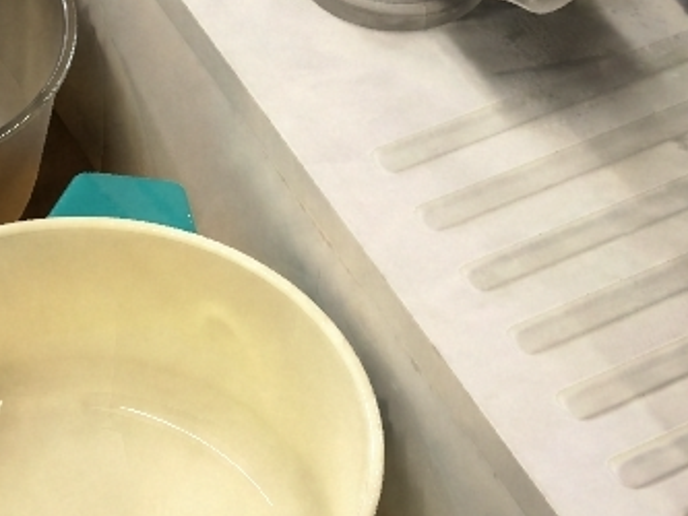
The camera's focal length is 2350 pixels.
<question>the point at (x=387, y=327) or the point at (x=85, y=102) nearer to camera</question>
<answer>the point at (x=387, y=327)</answer>
<question>distance from camera to the point at (x=189, y=162)?</question>
<answer>approx. 579 mm</answer>
<question>Estimate depth: the point at (x=569, y=153).</question>
<answer>approx. 515 mm</answer>
<question>how far between the point at (x=569, y=153) and the point at (x=222, y=316)</question>
<answer>approx. 90 mm</answer>
<question>Between the point at (x=60, y=226) and the point at (x=189, y=162), how far is it?</question>
<answer>approx. 58 mm</answer>
<question>Checking: how far is the point at (x=222, y=316) from my camera right now?</question>
<answer>approx. 543 mm</answer>
<question>How far into the scene is the point at (x=162, y=153), counting from the camera?</question>
<answer>approx. 595 mm</answer>
